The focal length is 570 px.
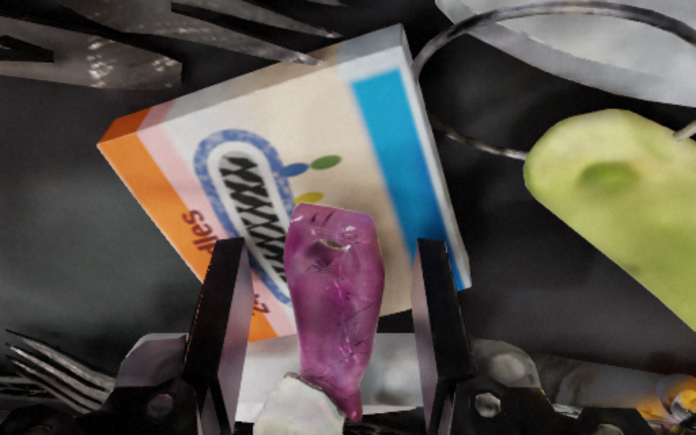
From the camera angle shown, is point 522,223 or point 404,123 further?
point 522,223

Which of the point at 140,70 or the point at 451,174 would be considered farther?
the point at 451,174

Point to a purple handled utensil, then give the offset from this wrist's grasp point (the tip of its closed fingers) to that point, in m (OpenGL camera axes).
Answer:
(336, 359), offset (0.001, -0.023, 0.002)

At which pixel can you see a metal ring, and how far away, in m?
(680, 31), 0.085 m

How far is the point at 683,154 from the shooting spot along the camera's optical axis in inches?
4.44

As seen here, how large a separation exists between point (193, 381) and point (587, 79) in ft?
0.295

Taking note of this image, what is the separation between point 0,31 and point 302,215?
0.225ft

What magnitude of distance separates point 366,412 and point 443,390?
8.2 centimetres

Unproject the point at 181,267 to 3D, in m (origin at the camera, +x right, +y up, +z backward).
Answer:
(-0.047, -0.014, -0.162)

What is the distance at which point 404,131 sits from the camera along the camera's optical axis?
0.116 metres

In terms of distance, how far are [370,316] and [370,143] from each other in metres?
0.036

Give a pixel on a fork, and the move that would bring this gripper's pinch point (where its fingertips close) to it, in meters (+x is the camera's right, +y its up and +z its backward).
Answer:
[132,16], offset (-0.039, 0.050, 0.023)

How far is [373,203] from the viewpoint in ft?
0.420

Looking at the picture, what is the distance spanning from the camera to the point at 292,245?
0.115m

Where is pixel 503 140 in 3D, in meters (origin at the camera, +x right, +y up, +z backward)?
(0.036, 0.018, -0.133)

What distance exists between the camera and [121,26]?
11.5cm

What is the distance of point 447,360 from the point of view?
0.342 ft

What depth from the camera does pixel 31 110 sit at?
130 mm

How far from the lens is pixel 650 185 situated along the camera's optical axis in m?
0.116

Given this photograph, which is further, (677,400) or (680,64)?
(677,400)
